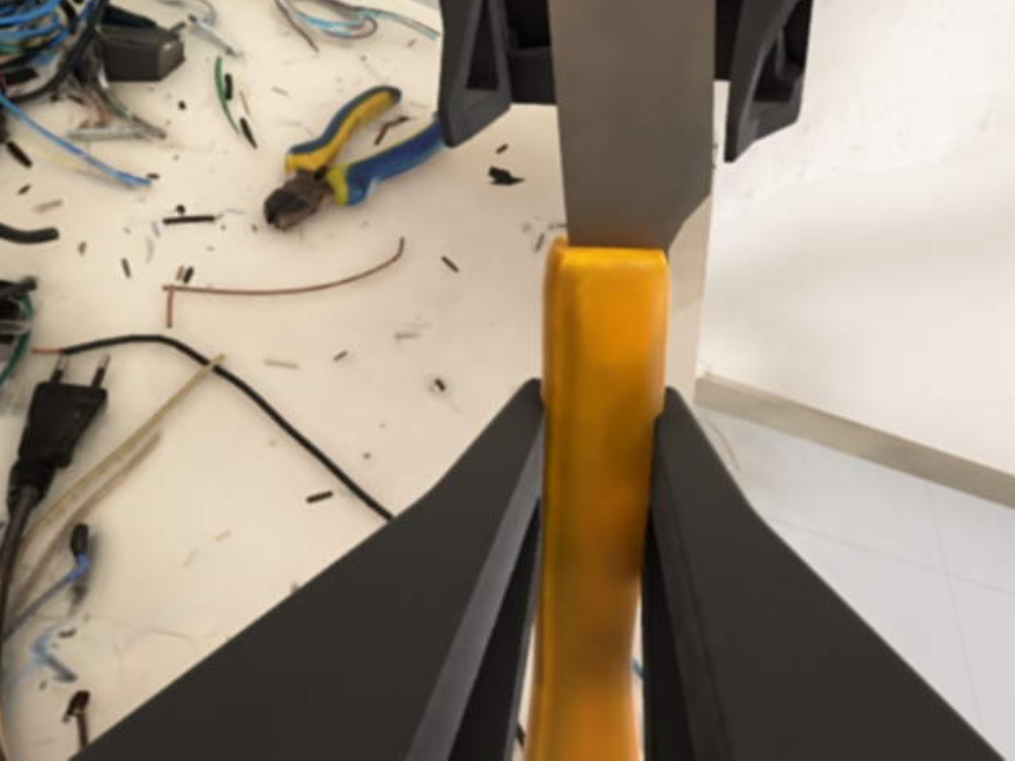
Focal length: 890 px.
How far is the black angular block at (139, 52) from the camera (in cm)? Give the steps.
True size ≈ 3.7 cm
Edges: (139, 15), (139, 82)
Apparent size = 82 - 15 = 67 px
Depth = focal length × true size / apparent size = 890 × 3.7 / 67 = 49.1 cm
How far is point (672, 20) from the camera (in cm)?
8.4
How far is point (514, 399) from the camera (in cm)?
10.3
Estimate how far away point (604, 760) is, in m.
0.124
